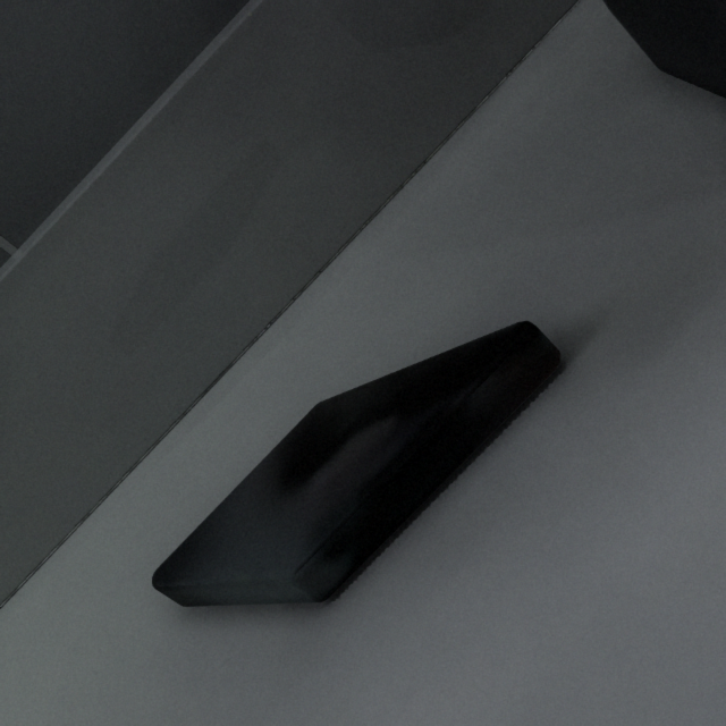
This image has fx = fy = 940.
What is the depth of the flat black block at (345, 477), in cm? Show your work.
Physical size: about 12.4 cm
Opposite edges: (219, 605), (489, 333)
Apparent size = sqrt((489 - 219)^2 + (605 - 333)^2) = 383 px
Distance = focal length * physical size / apparent size = 940 * 12.4 / 383 = 30.4 cm
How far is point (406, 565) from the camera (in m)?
0.266
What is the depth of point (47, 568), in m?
0.445
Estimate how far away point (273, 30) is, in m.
0.397
